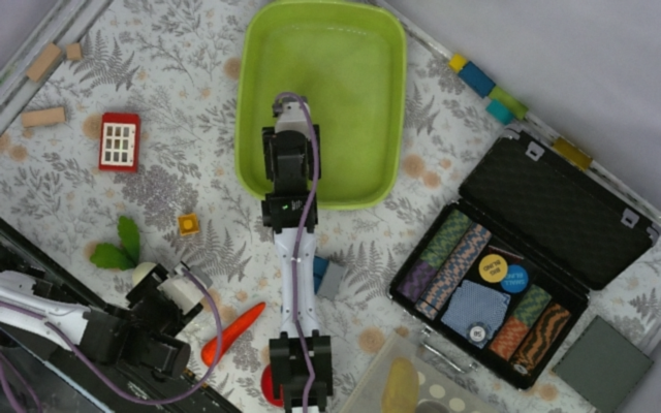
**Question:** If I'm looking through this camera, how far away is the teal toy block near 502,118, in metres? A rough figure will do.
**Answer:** 2.1

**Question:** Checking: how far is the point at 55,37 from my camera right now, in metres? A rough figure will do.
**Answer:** 2.2

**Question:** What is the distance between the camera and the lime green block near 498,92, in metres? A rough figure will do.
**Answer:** 2.2

